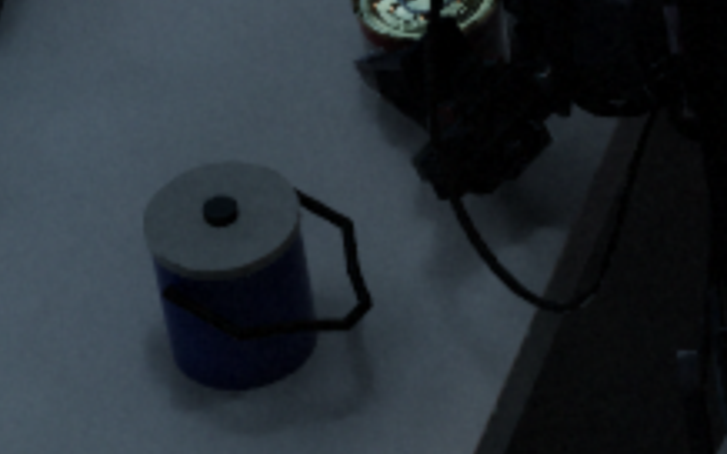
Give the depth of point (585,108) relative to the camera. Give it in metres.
2.17 m

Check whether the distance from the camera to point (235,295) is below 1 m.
nope

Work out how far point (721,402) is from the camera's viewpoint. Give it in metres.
1.94 m

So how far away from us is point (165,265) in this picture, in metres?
2.13 m

